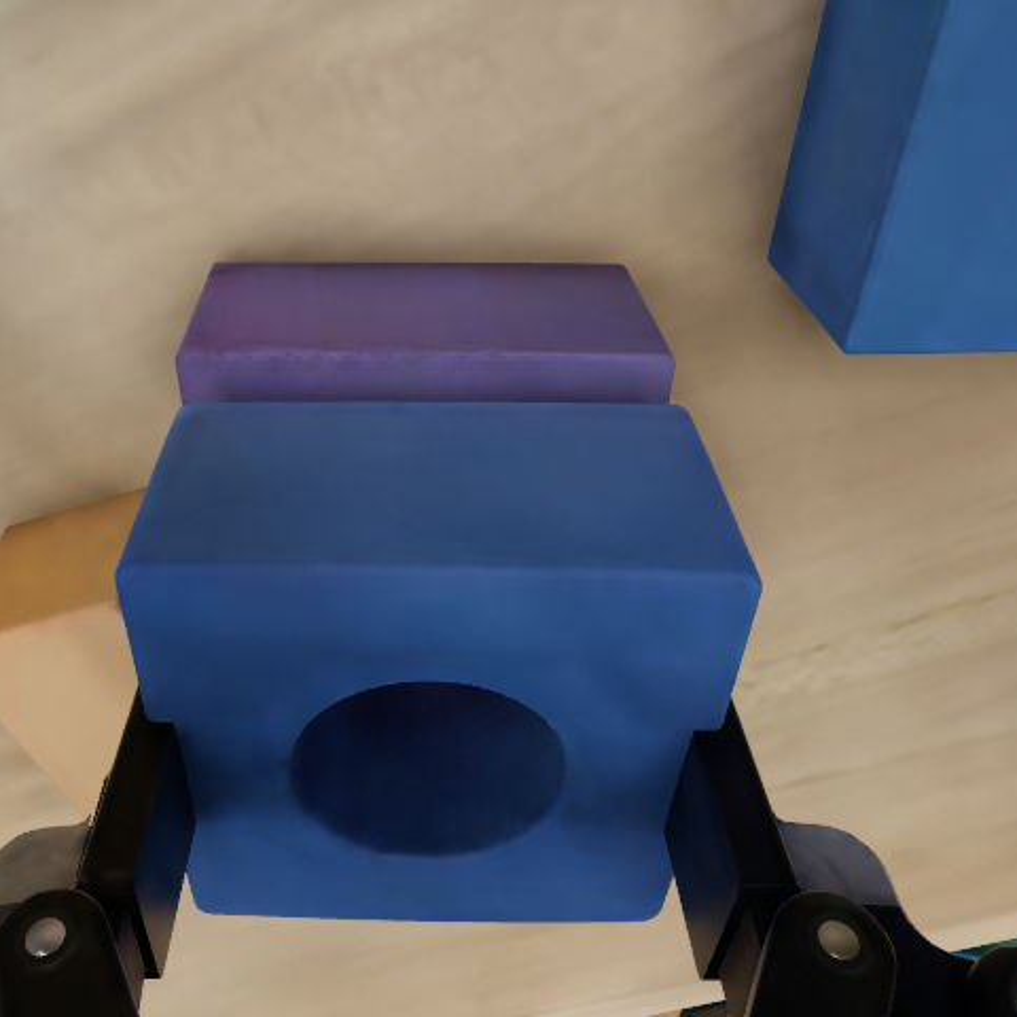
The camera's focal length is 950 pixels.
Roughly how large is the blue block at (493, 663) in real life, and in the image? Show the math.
Actual size ≈ 7.5 cm
Edge pixels: (133, 663), (741, 663)
Size in the image = 741 - 133 = 608 px
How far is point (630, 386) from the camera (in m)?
0.145
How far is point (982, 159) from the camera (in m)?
0.126
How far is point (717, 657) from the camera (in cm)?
11.5
